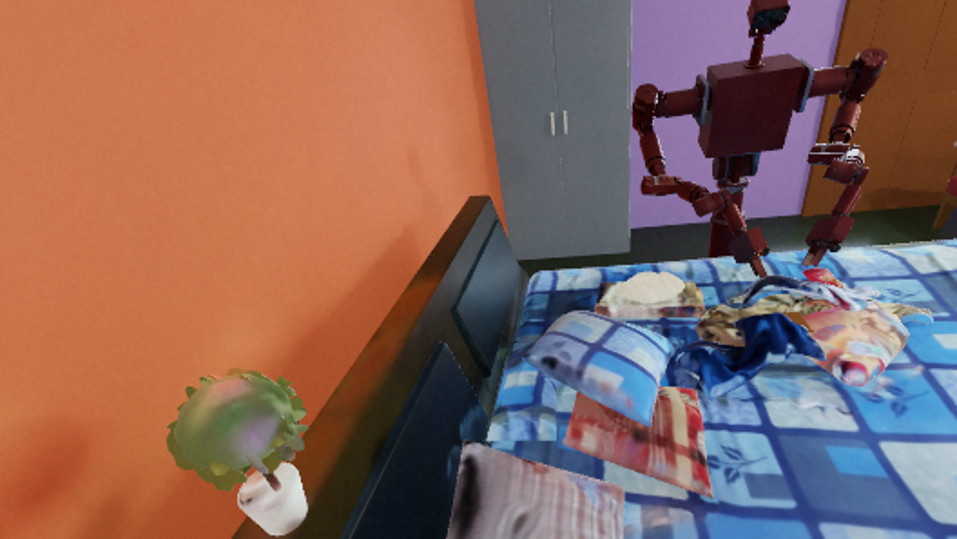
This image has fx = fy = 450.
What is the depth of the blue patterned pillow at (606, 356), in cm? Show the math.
Physical span ≈ 33.3 cm
Opposite edges: (549, 328), (659, 383)
Span in the image = √((659 - 549)² + (383 - 328)²) = 123 px
Distance from the camera = focal length × physical span / span in the image = 450 × 33.3 / 123 = 121.8 cm
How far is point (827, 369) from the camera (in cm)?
120.7
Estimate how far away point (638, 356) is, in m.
1.217
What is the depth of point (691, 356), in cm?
134.3
